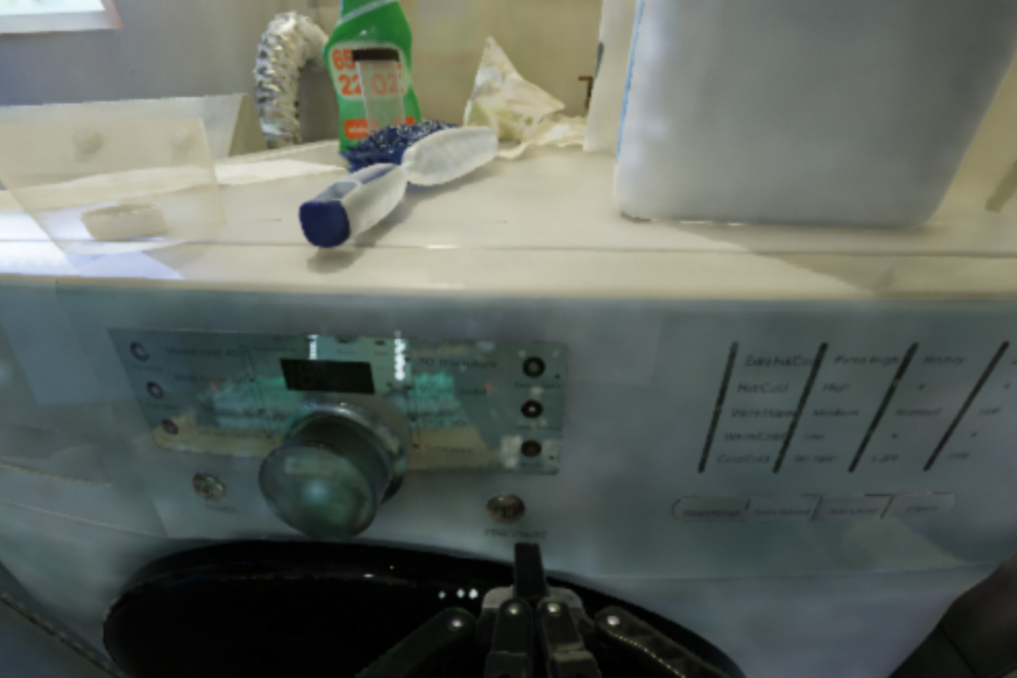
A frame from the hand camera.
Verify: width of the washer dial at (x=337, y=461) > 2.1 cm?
yes
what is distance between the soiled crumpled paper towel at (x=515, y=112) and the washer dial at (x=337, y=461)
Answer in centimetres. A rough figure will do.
54
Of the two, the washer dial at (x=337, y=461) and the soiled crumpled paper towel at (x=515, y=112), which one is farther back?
soiled crumpled paper towel
